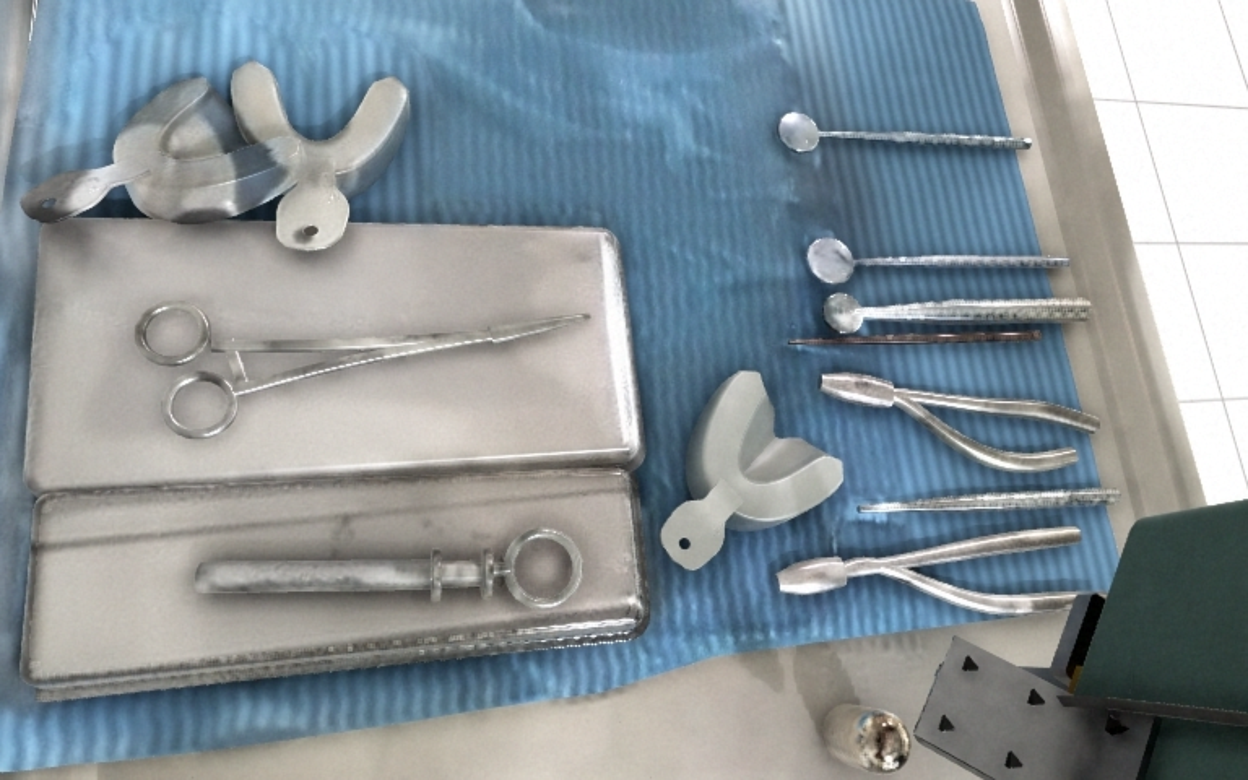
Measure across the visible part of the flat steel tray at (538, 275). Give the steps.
Actual size ≈ 21.4 cm
Endpoints: (31, 359), (631, 332)
Size in pixels = √((631 − 31)² + (359 − 332)²) = 601 px
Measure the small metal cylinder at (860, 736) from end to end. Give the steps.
Actual size ≈ 3.6 cm
Endpoints: (822, 727), (911, 749)
Size in pixels = √((911 − 822)² + (749 − 727)²) = 92 px
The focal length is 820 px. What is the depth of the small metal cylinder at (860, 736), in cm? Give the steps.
Distance = focal length × actual size / size in pixels = 820 × 3.6 / 92 = 32.1 cm
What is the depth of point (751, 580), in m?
0.336
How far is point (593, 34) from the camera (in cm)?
39.0
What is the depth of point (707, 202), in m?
0.380
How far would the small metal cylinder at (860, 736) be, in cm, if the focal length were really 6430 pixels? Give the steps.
Distance = focal length × actual size / size in pixels = 6430 × 3.6 / 92 = 251.6 cm
